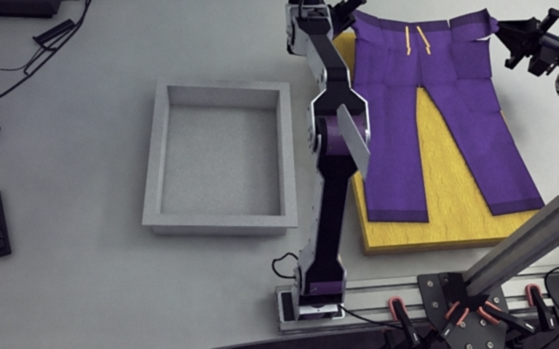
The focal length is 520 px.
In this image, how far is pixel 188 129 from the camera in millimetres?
1140

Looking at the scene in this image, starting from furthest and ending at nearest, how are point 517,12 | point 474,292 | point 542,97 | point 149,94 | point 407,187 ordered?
point 517,12, point 542,97, point 149,94, point 407,187, point 474,292

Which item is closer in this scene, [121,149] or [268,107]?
[121,149]

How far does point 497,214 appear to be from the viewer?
3.263 feet

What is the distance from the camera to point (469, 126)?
109.5cm

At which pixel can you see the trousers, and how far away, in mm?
(415, 63), 1138 mm

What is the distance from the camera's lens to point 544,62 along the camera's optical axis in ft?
3.559

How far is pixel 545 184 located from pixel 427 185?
1.142 ft

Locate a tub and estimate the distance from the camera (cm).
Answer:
(227, 145), 113.0 cm

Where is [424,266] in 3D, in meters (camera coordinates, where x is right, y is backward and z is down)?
(0.289, -1.041, 0.183)

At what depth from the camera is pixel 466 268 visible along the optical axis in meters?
1.049

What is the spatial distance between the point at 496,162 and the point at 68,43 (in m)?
0.991

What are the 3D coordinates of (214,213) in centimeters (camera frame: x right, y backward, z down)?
(-13.0, -104.5, 7.8)

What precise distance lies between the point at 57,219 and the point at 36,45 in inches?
18.25

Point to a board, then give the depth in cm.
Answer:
[442, 174], 103.3 cm

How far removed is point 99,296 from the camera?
0.943 meters

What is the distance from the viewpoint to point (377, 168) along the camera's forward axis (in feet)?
3.341

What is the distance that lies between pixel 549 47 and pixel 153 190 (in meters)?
0.873

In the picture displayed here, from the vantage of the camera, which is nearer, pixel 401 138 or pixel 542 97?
pixel 401 138

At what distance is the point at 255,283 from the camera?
98.6 centimetres
